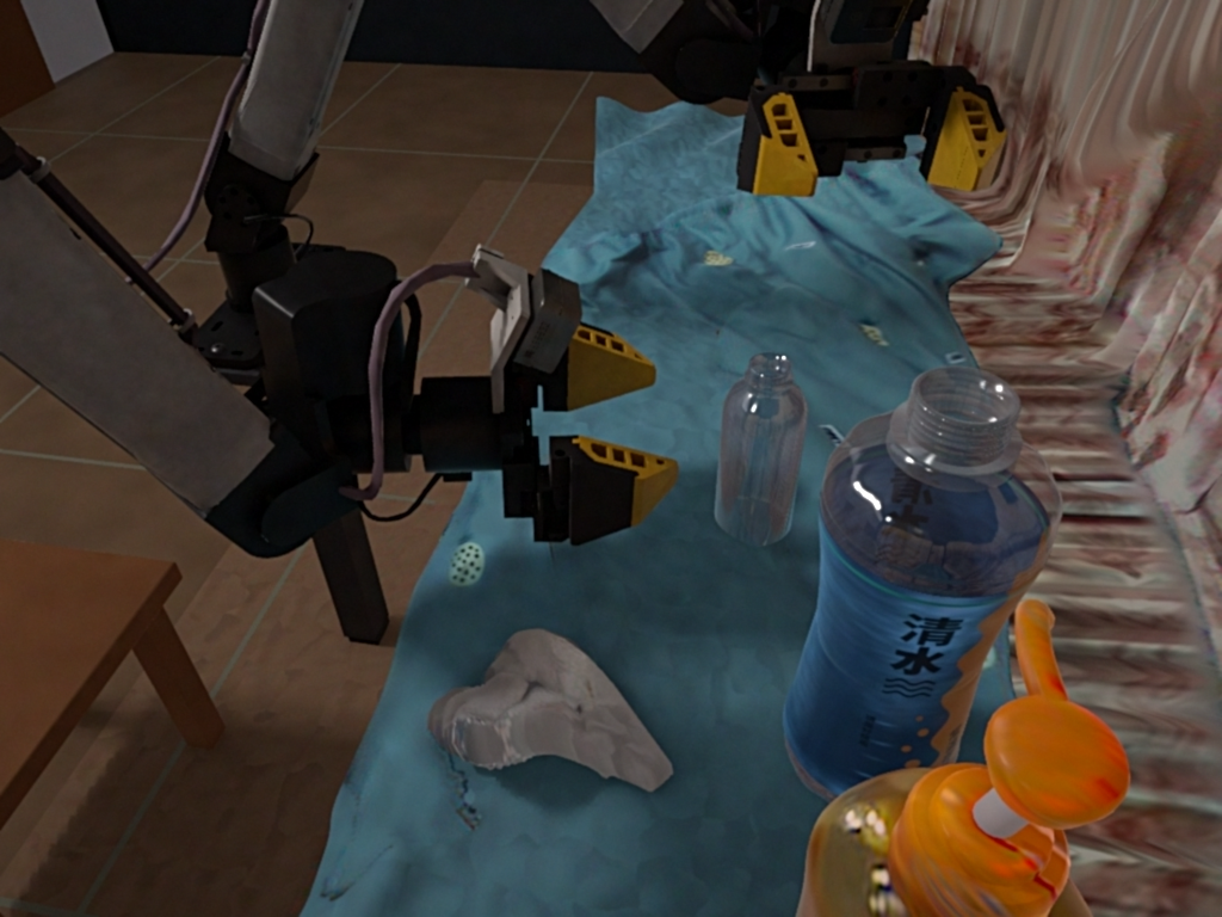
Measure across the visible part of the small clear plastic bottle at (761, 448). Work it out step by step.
True size ≈ 5.1 cm
Edges: (719, 442), (801, 455)
Size in pixels = √((801 - 719)² + (455 - 442)²) = 83 px
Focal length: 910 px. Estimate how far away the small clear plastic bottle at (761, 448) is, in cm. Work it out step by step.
Depth = focal length × true size / size in pixels = 910 × 5.1 / 83 = 55.9 cm
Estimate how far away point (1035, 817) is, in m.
0.177
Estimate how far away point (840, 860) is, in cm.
24.3
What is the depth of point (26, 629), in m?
0.803
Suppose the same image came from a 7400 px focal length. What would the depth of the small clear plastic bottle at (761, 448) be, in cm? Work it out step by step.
Depth = focal length × true size / size in pixels = 7400 × 5.1 / 83 = 454.7 cm
